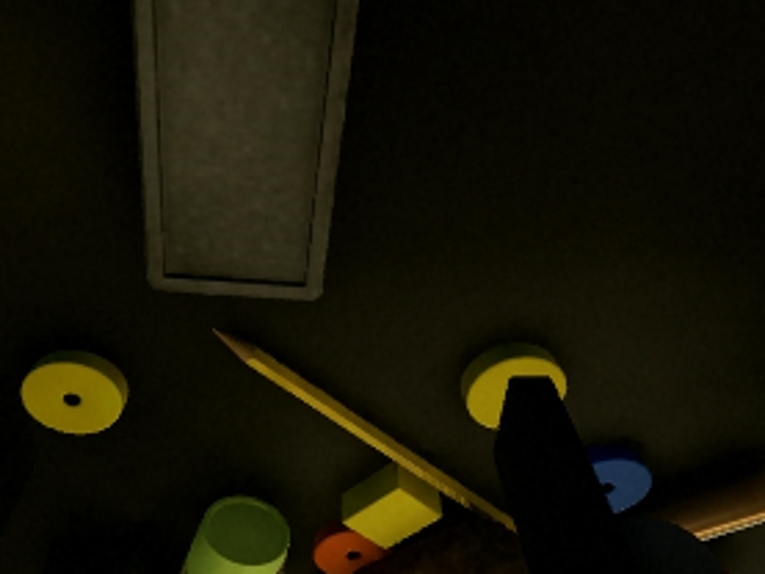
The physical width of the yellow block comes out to four centimetres.
